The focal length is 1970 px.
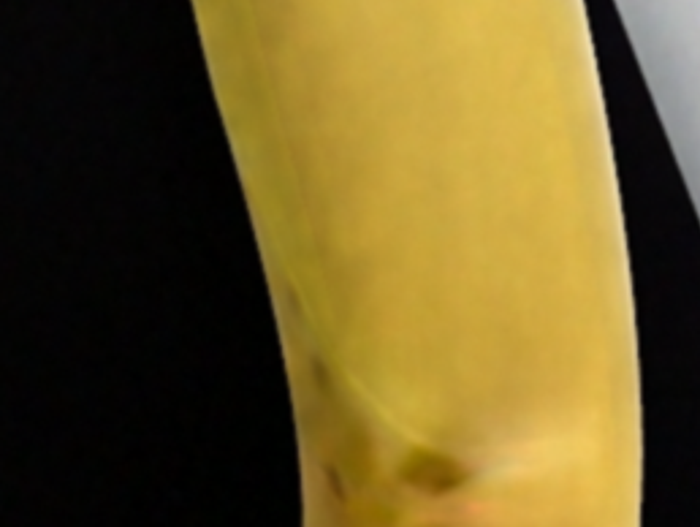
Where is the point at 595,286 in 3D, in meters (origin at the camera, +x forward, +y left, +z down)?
(0.165, -0.021, 0.002)

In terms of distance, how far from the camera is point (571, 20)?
158 millimetres

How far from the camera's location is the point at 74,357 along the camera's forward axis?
9.41 inches

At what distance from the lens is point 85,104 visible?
0.224 m

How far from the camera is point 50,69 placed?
0.222m

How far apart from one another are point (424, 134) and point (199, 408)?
0.096m

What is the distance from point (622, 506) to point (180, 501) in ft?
0.282

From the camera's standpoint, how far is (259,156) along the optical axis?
16.3 cm

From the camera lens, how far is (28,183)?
0.749 feet

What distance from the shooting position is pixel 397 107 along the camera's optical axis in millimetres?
153

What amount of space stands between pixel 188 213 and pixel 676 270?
58 millimetres

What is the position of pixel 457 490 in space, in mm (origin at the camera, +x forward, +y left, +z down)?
(169, -9, 19)

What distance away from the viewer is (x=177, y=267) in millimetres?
233

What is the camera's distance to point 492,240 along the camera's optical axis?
159 mm

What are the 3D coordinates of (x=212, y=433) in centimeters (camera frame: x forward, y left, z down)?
(24.4, 1.7, 2.1)

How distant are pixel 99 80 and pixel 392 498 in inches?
2.87
